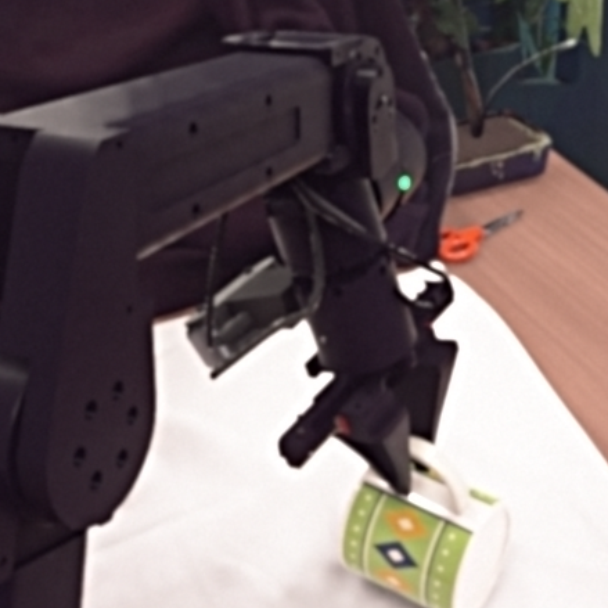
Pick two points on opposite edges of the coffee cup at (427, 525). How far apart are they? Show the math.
Real size ≈ 11.1 cm
Opposite edges: (353, 488), (502, 563)
Size in the image = √((502 - 353)² + (563 - 488)²) = 167 px
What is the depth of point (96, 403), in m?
0.29
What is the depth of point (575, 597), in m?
0.63
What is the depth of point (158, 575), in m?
0.67
